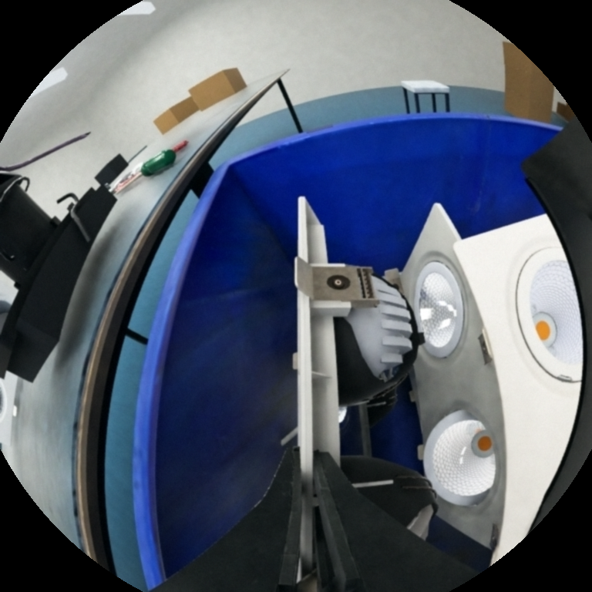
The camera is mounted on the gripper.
For the green screwdriver seen at <156, 163> and the spot at <176, 491>, whose distance to the camera is larger?
The green screwdriver seen at <156, 163>.
When you look at this photo, can you tell me which of the two, the spot at <201, 462> or the spot at <398, 143>, is positioned farther away from the camera that took it?
The spot at <398, 143>.
Range to the spot at <280, 276>?
11.0 inches.
am i right that the spot at <478, 250> is further from camera than the spot at <516, 431>
Write 1 for yes and 0 for no.
1
How far does the spot at <289, 193> lie from the point of view of this shot?
9.0 inches.
For the log: distance between the green screwdriver seen at <156, 163> and the spot at <176, 491>?
11.6 inches.
Please estimate how far the spot at <289, 193> lies from the spot at <280, 276>.
3.9 inches.
